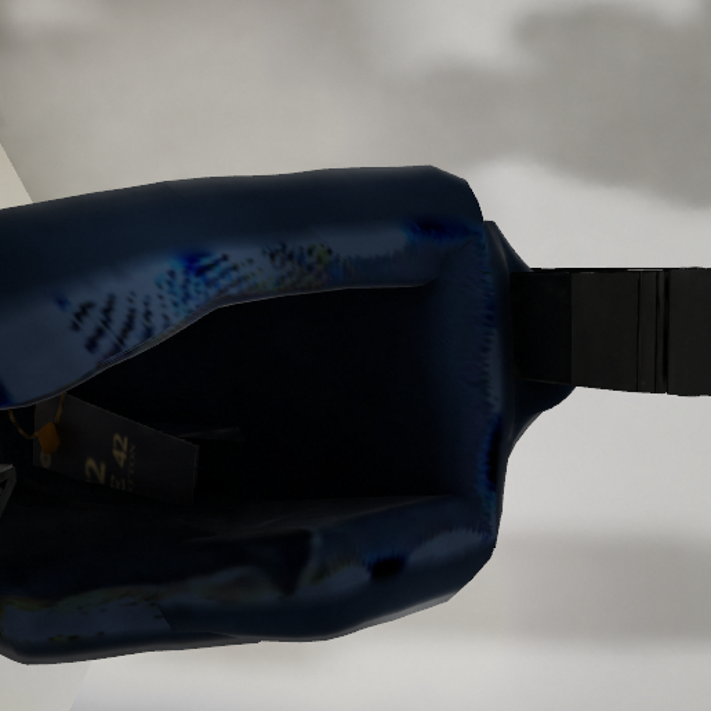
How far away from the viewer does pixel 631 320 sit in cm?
23.7

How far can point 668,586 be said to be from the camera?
0.676m

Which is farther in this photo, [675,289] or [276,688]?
[276,688]

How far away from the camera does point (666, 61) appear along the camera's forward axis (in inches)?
18.10

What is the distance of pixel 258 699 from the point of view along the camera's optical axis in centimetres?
88.2

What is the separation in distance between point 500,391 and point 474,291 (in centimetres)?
2.5

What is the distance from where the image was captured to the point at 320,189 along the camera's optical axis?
0.771 ft

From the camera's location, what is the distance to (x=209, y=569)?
23.4cm

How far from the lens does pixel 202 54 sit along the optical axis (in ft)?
1.659

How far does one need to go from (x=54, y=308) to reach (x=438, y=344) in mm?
101

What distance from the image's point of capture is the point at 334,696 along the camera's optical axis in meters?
0.852

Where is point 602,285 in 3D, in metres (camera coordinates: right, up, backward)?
(0.054, 0.015, -0.243)

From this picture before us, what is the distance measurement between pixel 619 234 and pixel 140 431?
0.285 meters

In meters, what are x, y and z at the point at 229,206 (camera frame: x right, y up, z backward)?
(-0.025, 0.029, -0.218)

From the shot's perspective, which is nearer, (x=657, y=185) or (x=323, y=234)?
(x=323, y=234)

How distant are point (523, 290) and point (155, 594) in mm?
112

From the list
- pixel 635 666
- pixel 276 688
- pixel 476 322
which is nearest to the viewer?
pixel 476 322

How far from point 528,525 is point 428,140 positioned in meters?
0.267

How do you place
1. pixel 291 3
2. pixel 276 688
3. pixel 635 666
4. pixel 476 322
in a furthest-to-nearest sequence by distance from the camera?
pixel 276 688, pixel 635 666, pixel 291 3, pixel 476 322

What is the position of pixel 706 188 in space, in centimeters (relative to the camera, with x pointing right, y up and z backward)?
(15.5, 7.4, -49.4)

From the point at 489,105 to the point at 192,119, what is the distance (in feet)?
0.469

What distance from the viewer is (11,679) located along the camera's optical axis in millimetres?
514
